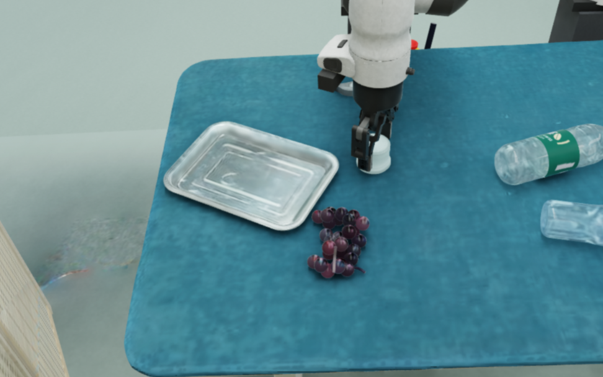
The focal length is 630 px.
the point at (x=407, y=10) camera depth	82.3 cm
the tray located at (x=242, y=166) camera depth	107.8 cm
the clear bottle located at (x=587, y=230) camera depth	89.2 cm
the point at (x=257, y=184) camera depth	104.6 cm
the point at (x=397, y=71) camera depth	88.4 cm
